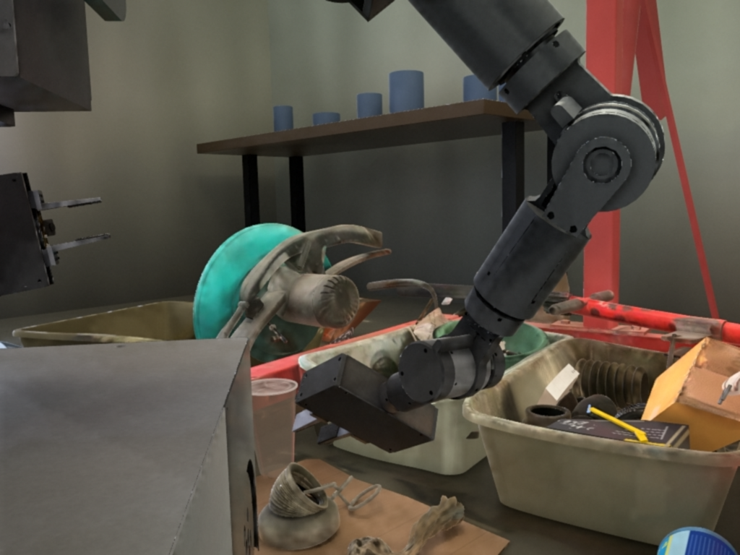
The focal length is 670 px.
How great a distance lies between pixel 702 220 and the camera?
2.35 metres

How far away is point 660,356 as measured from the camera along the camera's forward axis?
4.377 feet

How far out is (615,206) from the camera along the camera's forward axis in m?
0.44

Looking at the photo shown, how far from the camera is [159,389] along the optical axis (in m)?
0.58

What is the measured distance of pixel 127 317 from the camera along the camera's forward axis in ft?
7.07

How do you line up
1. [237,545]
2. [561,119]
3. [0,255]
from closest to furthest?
[561,119] → [237,545] → [0,255]

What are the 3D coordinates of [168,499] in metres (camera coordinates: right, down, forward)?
(-0.108, 0.120, 0.358)

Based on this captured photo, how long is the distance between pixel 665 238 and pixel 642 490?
1769mm

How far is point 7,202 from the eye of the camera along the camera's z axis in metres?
0.88

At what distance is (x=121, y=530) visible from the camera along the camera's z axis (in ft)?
1.06

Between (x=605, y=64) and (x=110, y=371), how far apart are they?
1266 mm

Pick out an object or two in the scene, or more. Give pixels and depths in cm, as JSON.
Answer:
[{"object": "gnarled grey-brown strip", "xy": [439, 521], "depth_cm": 91.9}, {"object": "red metal bar", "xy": [689, 332], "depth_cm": 122.3}]

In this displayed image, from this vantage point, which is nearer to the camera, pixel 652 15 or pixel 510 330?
pixel 510 330

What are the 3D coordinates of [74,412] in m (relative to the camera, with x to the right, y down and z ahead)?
(-0.230, 0.105, 0.519)

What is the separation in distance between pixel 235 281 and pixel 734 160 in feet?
5.78

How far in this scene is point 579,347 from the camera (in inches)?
56.13

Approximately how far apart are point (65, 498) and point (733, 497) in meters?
1.03

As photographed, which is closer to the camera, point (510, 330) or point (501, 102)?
point (510, 330)
